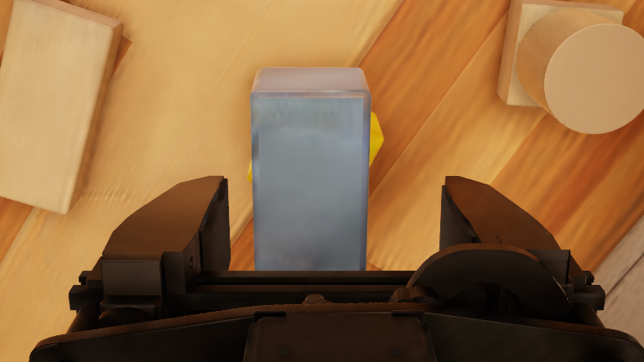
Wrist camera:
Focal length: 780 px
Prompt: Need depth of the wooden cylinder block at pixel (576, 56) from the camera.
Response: 19.8 centimetres

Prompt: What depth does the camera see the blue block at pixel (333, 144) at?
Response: 19.0 centimetres

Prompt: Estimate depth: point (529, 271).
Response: 13.1 centimetres

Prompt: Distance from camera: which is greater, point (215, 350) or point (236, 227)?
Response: Point (236, 227)

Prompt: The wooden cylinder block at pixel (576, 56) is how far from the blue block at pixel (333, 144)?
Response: 6.7 centimetres

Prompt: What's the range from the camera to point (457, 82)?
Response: 24.5 centimetres

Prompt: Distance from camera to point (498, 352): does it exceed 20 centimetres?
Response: No

